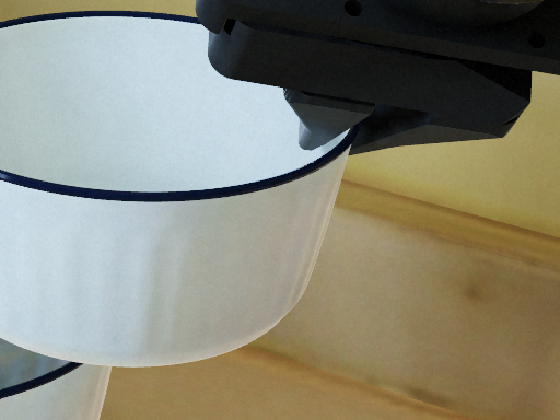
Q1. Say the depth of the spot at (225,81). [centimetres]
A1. 57.7

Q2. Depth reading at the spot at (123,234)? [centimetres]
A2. 48.4

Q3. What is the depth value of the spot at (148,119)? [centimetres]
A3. 58.5

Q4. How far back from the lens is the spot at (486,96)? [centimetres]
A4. 46.9

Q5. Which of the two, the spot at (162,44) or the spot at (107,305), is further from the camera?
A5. spot at (162,44)

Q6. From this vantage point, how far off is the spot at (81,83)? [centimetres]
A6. 57.9

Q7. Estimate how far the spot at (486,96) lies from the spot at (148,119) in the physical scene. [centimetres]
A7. 14.1

